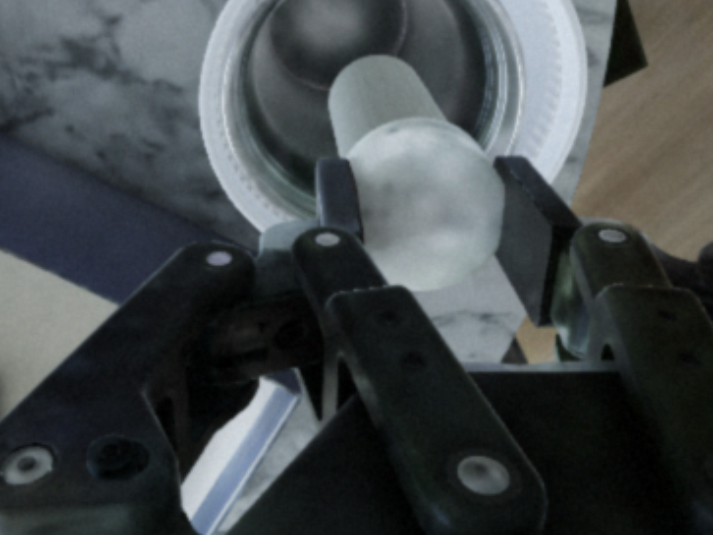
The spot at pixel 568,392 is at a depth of 10.0 cm.
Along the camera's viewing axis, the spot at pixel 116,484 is 7.8 cm out.
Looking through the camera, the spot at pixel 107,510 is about 7.6 cm away.
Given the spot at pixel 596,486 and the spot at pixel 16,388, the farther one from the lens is the spot at pixel 16,388.
